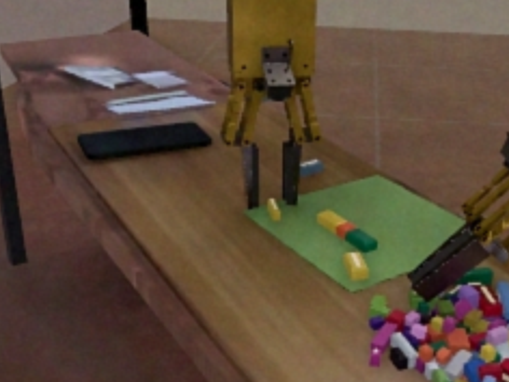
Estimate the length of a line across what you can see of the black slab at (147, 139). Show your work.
Physical span ≈ 15.8 cm
Endpoints: (82, 147), (207, 133)
Span in pixels = √((207 − 82)² + (147 − 133)²) = 126 px
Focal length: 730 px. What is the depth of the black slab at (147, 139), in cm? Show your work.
Distance = focal length × physical span ÷ span in pixels = 730 × 15.8 ÷ 126 = 91.5 cm
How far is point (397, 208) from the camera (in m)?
0.818
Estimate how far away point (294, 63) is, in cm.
73.0
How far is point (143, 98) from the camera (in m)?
1.133
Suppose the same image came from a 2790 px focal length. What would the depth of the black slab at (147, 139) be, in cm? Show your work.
Distance = focal length × physical span ÷ span in pixels = 2790 × 15.8 ÷ 126 = 349.9 cm
